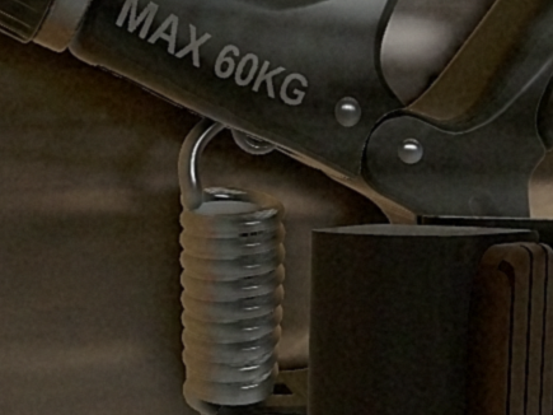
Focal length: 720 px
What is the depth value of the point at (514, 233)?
about 56 mm
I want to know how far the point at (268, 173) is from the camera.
about 121 mm
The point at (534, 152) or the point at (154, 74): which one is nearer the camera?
the point at (154, 74)
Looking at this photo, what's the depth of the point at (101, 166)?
about 110 mm
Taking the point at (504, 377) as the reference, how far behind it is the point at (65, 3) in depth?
about 37 mm
